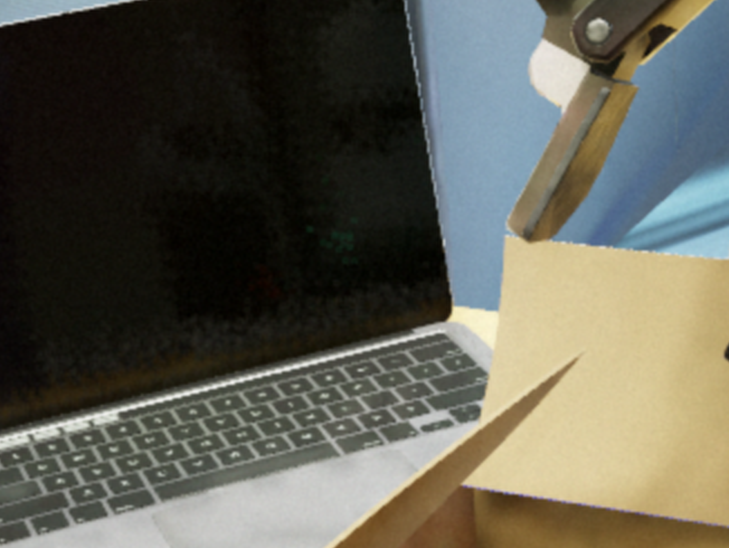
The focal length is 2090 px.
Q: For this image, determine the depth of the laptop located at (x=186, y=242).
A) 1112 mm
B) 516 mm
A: A
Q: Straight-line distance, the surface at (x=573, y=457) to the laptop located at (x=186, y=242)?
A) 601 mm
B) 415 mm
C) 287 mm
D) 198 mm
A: A
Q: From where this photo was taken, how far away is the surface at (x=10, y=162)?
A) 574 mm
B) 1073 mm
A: B
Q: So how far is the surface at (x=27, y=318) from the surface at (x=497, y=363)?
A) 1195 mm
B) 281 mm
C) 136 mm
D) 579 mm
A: D
